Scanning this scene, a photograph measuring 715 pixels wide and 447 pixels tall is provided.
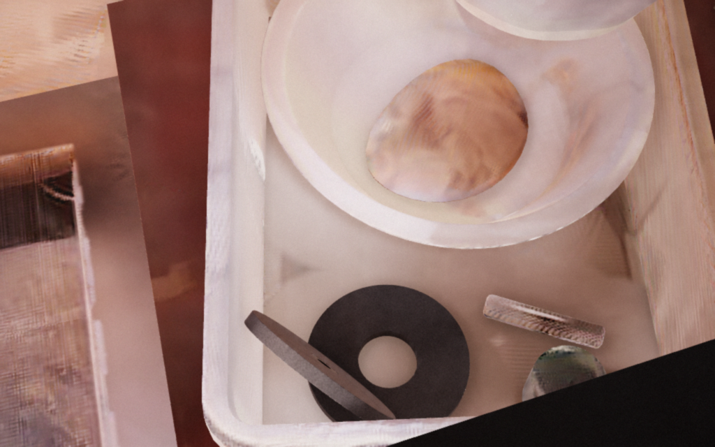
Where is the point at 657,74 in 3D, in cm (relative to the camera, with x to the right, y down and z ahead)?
(27.6, -13.7, 102.8)

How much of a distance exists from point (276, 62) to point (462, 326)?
0.978 feet

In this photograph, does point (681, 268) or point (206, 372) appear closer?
point (206, 372)

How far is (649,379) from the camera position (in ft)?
0.809

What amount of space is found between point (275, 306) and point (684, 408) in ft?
2.677

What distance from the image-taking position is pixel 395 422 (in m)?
0.844

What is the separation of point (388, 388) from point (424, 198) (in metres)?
0.192

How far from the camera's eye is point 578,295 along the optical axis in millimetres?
1059

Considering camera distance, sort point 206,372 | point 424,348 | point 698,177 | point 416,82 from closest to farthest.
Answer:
1. point 206,372
2. point 698,177
3. point 424,348
4. point 416,82

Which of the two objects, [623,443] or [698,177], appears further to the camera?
[698,177]

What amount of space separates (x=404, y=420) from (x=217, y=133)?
292 millimetres

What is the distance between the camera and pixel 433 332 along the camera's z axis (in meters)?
1.024

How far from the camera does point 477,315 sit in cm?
104.7

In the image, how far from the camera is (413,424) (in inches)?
33.22

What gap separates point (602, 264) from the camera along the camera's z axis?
1075 mm

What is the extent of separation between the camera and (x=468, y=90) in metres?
1.118

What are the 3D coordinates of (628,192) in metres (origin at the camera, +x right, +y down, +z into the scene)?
(0.269, -0.031, 1.107)
